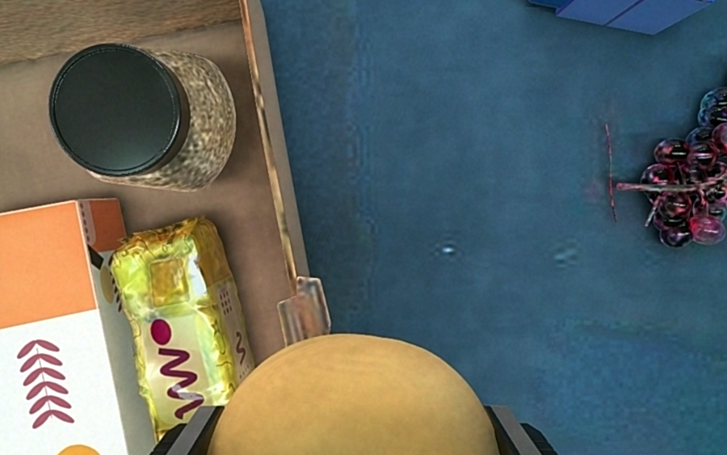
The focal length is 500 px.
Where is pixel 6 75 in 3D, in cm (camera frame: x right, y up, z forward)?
(-24.6, 10.5, 33.7)

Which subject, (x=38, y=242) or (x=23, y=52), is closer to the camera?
(x=38, y=242)

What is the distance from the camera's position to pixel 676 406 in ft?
1.173

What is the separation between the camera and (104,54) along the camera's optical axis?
0.241 metres

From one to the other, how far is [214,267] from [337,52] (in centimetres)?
16.6

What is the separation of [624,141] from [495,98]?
93mm

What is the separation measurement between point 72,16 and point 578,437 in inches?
16.75

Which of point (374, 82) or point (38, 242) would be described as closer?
point (38, 242)

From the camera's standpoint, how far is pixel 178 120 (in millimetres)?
245

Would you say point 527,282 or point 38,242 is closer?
point 38,242

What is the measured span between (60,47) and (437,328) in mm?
317

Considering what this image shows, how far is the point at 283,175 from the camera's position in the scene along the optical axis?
0.270 meters

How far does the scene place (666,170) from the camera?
1.073 feet

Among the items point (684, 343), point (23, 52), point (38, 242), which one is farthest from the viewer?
point (684, 343)

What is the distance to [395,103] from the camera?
1.124ft

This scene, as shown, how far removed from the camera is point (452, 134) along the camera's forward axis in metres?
0.344

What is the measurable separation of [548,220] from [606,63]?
0.113m

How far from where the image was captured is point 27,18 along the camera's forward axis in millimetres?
279

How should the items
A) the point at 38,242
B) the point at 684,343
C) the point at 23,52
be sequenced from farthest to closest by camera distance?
the point at 684,343 → the point at 23,52 → the point at 38,242

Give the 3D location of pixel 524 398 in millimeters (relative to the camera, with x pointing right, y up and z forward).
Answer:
(113, -119, 357)

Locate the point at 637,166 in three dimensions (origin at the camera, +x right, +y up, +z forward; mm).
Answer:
(187, 42, 346)

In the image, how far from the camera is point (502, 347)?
354 mm

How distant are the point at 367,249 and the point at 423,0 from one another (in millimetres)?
174
